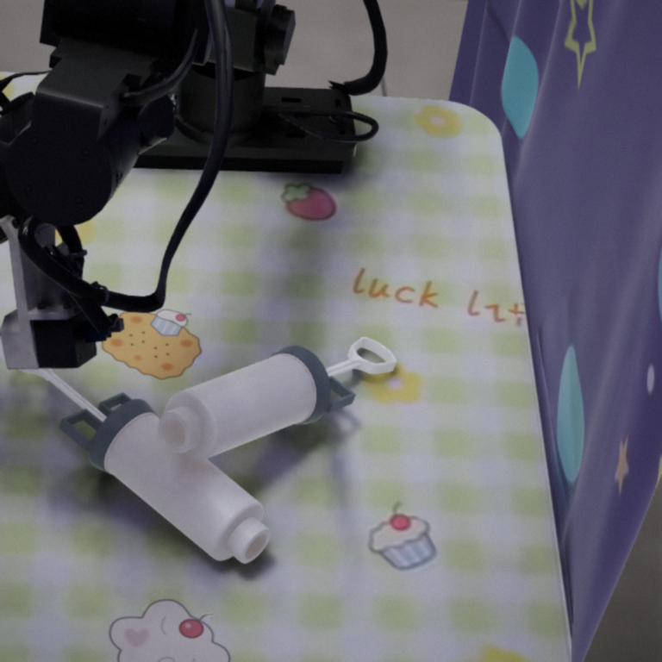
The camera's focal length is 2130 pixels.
Prompt: Say which is nearer to the lens: the white cylinder near (177, 484) or the spot at (129, 201).
Response: The white cylinder near (177, 484)

Prompt: From the camera's point of view, is the spot at (65, 58) more than 70 centimetres away? (yes/no)
Response: Yes

Prompt: What's the camera's distance to the spot at (409, 457)? Write numbers in words.
Response: One hundred thirty-eight centimetres

Prompt: Need depth of the spot at (321, 348) from the camera. Write numbers in words.
Response: One hundred forty-four centimetres

Prompt: Tell me the distance from the viewpoint to the spot at (189, 535). Write numbers in words.
Response: One hundred thirty centimetres

Prompt: For this image, determine the depth of the spot at (71, 550). Write numbers in words.
Response: One hundred thirty centimetres

